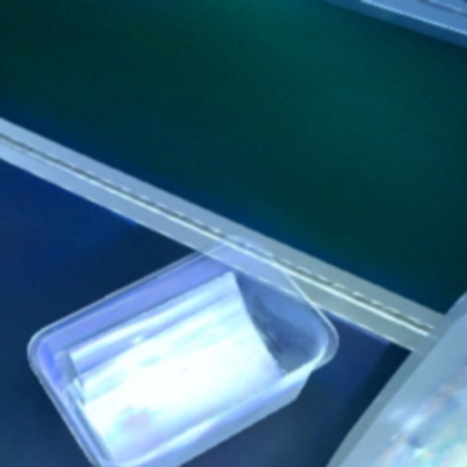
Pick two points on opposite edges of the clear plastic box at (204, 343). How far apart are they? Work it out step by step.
True size: about 17.1 cm
Endpoints: (66, 423), (300, 289)
Apparent size = sqrt((300 - 66)^2 + (423 - 289)^2) = 270 px
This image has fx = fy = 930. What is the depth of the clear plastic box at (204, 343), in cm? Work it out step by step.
Depth = focal length * true size / apparent size = 930 * 17.1 / 270 = 58.9 cm
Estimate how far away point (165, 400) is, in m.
0.584
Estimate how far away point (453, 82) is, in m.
0.804
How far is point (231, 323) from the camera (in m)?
0.609
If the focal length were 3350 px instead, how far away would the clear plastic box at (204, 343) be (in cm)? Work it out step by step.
Depth = focal length * true size / apparent size = 3350 * 17.1 / 270 = 212.2 cm
